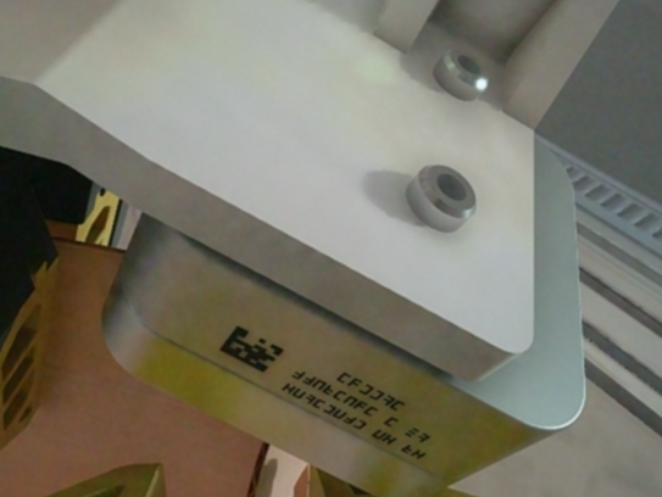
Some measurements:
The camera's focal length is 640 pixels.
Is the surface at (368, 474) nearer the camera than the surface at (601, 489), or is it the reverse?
The surface at (368, 474)
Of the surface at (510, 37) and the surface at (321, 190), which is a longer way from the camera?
The surface at (510, 37)
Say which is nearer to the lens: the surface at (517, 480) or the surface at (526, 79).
The surface at (526, 79)
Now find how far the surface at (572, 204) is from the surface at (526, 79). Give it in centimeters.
Approx. 1.7 centimetres
